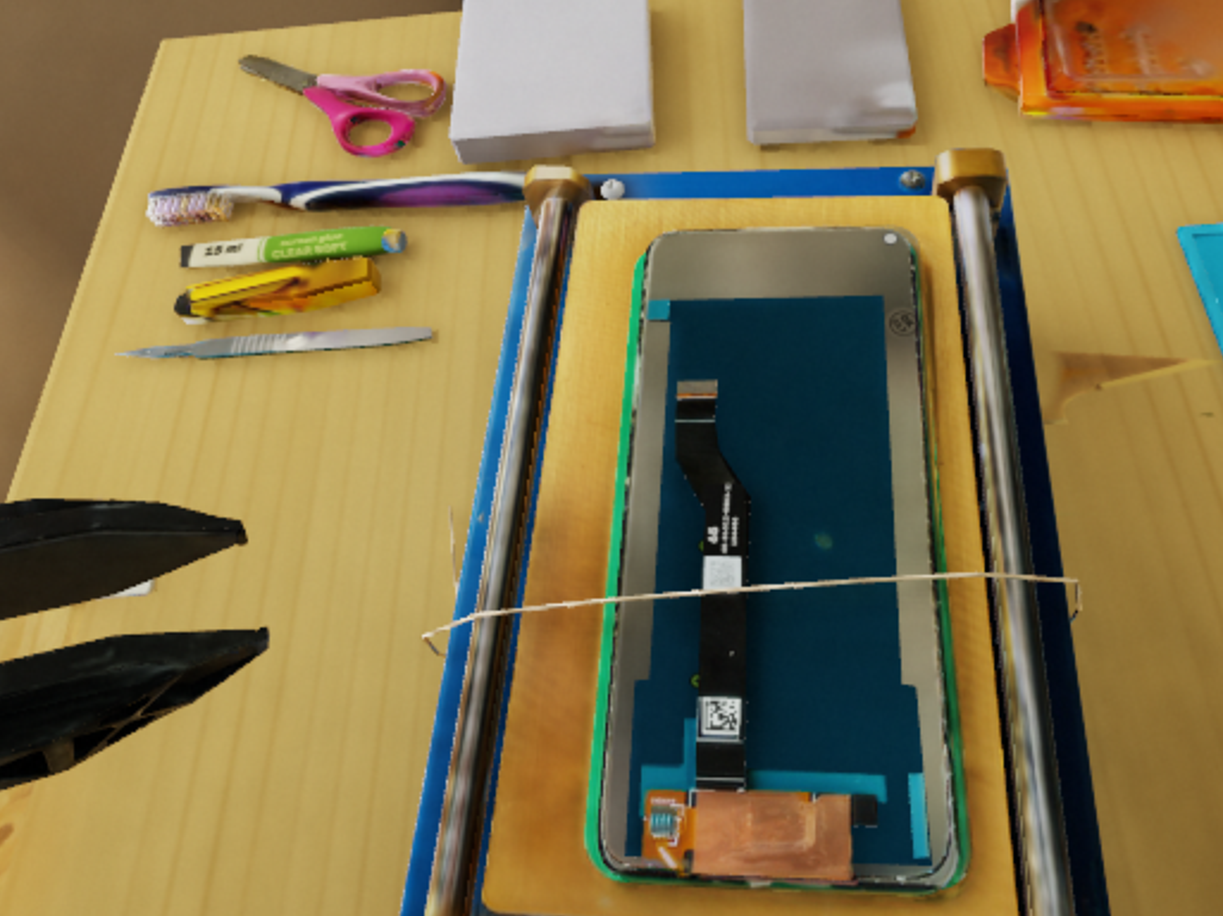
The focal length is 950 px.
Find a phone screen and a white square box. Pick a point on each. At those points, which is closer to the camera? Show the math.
Phone screen: at (828, 392), depth: about 24.2 cm
White square box: at (594, 48), depth: about 44.9 cm
Depths: 24.2 < 44.9
Closer to the camera: phone screen
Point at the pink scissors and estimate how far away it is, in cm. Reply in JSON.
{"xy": [399, 115], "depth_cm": 45.5}
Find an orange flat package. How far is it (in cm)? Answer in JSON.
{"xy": [1085, 20], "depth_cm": 43.8}
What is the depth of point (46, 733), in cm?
17.5
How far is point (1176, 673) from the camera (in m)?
0.313
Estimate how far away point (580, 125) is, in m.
0.427
